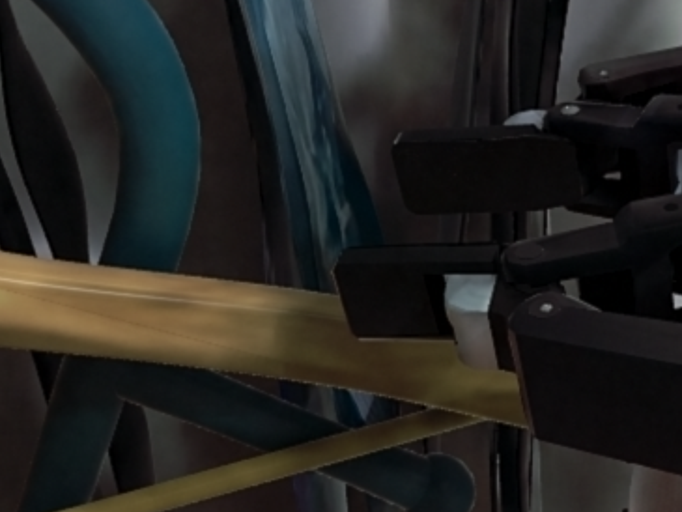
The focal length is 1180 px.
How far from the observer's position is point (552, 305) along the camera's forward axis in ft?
0.725

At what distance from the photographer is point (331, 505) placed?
1.475 feet

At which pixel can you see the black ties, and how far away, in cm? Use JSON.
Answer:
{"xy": [535, 19], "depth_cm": 34.2}

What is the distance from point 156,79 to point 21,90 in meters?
0.065

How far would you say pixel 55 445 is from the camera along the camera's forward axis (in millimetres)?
329

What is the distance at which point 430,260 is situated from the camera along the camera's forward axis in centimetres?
24.7

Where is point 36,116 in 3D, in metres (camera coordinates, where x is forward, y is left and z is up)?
(0.324, 0.081, 0.038)

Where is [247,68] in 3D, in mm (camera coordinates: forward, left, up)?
(325, 25, 52)

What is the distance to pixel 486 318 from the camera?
0.771ft

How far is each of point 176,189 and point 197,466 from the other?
0.764 ft

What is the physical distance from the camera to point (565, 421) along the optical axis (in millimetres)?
224

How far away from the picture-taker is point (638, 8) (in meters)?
0.375

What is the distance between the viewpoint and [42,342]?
0.907ft
